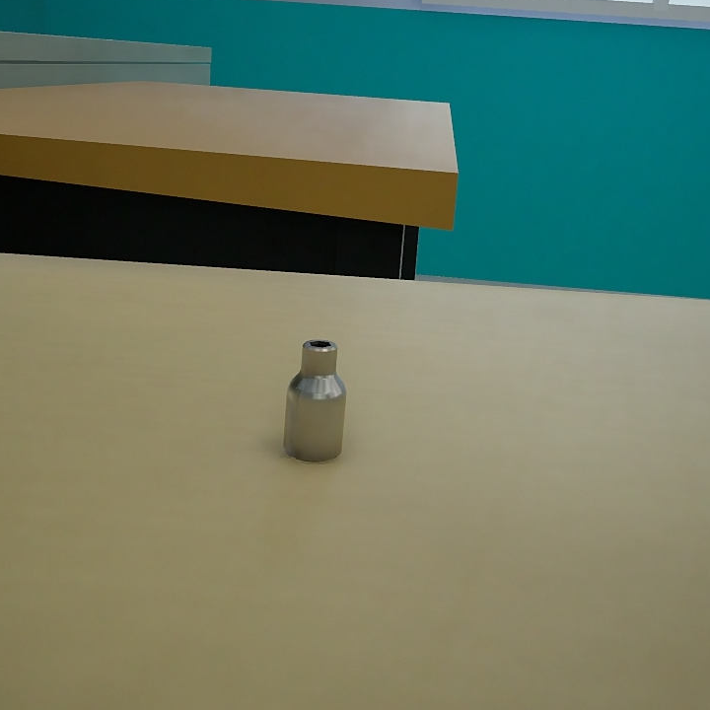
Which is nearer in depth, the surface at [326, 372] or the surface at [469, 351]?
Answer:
the surface at [326, 372]
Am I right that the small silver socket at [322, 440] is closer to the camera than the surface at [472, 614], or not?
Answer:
no
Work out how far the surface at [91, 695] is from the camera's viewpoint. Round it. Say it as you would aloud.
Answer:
twelve centimetres
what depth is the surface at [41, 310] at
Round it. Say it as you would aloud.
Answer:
twenty-eight centimetres
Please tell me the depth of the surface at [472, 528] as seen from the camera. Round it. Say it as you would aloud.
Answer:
seventeen centimetres
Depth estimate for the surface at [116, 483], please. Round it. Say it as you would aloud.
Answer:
seventeen centimetres
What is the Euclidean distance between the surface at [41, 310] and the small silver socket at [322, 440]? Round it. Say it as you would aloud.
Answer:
thirteen centimetres
